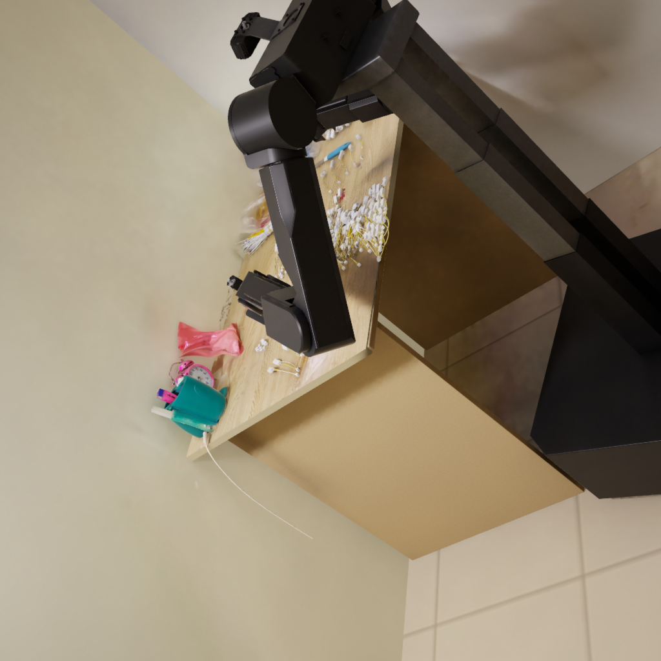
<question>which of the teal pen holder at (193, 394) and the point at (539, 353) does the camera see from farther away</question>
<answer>point at (539, 353)</answer>
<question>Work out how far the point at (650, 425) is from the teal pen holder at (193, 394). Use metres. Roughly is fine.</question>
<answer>1.0</answer>
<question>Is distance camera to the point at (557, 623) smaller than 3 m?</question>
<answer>Yes.</answer>
